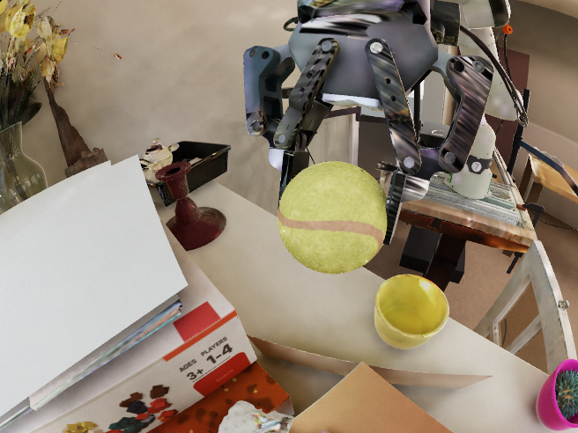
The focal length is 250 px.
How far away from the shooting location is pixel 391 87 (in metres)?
0.097

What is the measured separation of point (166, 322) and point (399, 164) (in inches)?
4.79

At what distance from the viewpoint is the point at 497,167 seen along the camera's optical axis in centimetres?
95.0

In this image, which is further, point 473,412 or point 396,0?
point 473,412

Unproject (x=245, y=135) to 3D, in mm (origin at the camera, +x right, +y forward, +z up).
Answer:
(-144, 798, 270)

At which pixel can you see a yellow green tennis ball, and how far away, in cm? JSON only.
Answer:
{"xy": [334, 194], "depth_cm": 11.2}

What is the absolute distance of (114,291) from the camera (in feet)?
0.257

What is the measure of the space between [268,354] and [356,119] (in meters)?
1.045

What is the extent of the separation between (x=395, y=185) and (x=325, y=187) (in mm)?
35

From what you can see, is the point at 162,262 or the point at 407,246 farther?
the point at 407,246

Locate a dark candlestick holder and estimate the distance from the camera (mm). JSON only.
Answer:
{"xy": [187, 225], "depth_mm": 297}

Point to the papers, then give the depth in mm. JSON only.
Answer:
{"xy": [37, 330], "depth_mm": 60}

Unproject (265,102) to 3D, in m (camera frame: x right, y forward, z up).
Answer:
(-0.015, 0.153, 0.074)

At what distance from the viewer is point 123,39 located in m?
0.418

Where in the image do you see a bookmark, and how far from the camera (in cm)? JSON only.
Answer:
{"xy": [265, 348], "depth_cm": 15.4}

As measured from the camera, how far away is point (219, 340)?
0.302ft

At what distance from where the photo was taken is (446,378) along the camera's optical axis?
10.9cm

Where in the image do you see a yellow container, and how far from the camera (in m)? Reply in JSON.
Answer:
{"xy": [414, 301], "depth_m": 0.190}

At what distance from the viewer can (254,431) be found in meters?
0.083

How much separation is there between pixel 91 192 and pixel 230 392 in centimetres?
18.6

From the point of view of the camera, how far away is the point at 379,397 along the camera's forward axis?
9.6cm

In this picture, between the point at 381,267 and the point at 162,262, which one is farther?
the point at 381,267
